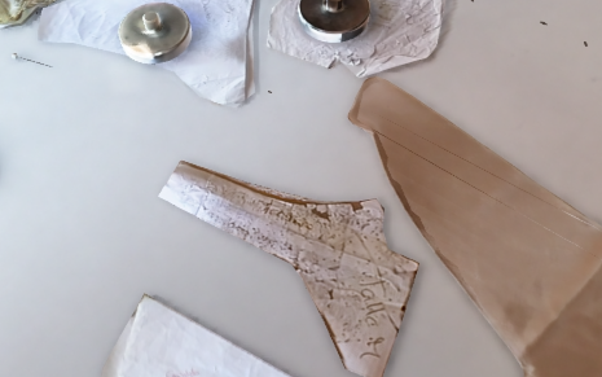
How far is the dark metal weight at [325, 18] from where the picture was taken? 52 centimeters
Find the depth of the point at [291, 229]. 42 centimeters
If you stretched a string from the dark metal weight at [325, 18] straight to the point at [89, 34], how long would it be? 23 centimeters
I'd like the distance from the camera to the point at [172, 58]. 51 centimeters
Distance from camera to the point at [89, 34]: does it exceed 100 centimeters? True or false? false
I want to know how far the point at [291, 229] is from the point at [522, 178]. 19 centimeters
